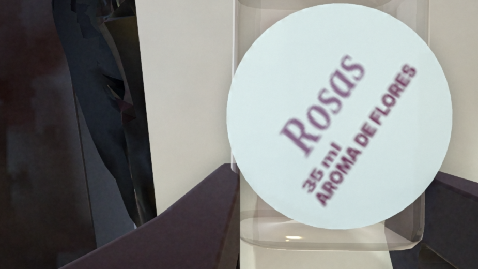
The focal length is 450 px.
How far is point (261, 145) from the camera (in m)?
0.060
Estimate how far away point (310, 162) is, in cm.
6.0
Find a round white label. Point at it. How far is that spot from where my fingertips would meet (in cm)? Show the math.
Where the fingertips would meet: at (314, 196), depth ≈ 7.9 cm
Round white label: at (330, 107), depth ≈ 6.0 cm
Forward = object depth - fingertip depth = 6.0 - 7.9 = -1.9 cm
Right of the fingertips ≈ -0.1 cm
Down from the fingertips ≈ -1.4 cm
Distance = sqrt(forward^2 + right^2 + down^2) = sqrt((-1.9)^2 + (-0.1)^2 + (-1.4)^2) = 2.4 cm
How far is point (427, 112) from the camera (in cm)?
6.0
